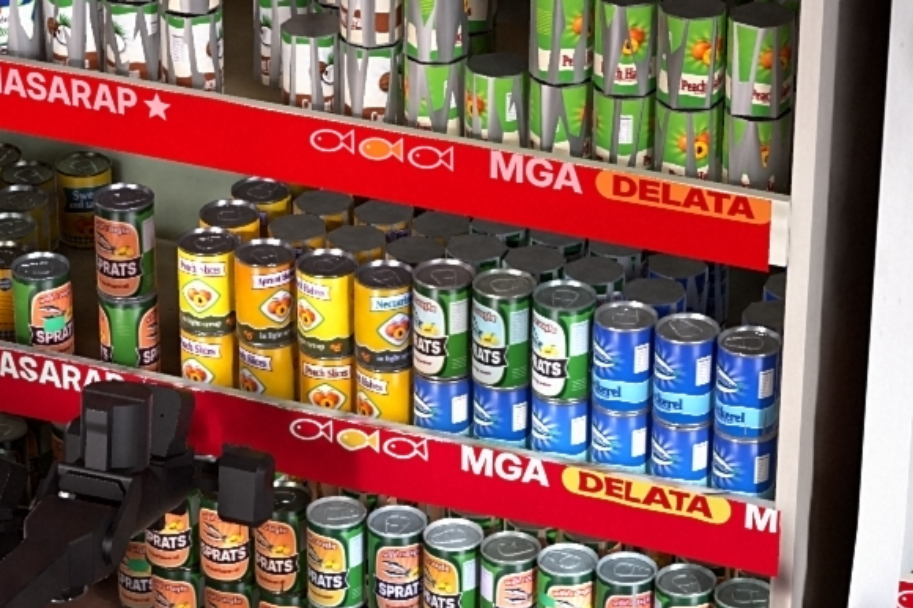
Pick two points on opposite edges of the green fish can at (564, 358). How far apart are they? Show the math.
True span ~ 10.4 cm
Opposite edges: (564, 279), (564, 403)
Apparent span = 403 - 279 = 124 px
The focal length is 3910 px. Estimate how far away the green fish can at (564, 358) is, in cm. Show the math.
Distance = focal length * true span / apparent span = 3910 * 10.4 / 124 = 327.9 cm
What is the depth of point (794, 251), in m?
3.10
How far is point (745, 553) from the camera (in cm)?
324.1
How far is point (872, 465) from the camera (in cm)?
315.1
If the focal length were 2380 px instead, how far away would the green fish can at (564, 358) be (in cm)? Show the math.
Distance = focal length * true span / apparent span = 2380 * 10.4 / 124 = 199.6 cm
